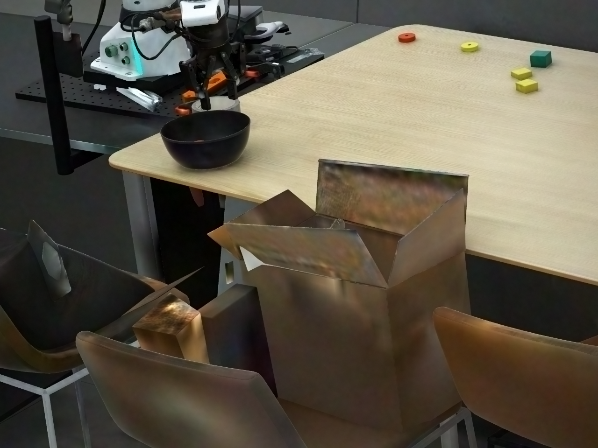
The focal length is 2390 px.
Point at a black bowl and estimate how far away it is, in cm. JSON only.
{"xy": [218, 124], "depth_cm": 456.1}
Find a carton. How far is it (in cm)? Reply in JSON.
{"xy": [366, 381], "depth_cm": 393.0}
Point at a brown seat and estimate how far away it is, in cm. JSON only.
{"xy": [16, 356], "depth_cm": 427.7}
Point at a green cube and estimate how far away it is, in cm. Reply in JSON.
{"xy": [538, 57], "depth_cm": 476.9}
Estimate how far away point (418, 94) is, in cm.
470.9
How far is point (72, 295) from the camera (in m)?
4.390
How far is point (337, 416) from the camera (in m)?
4.017
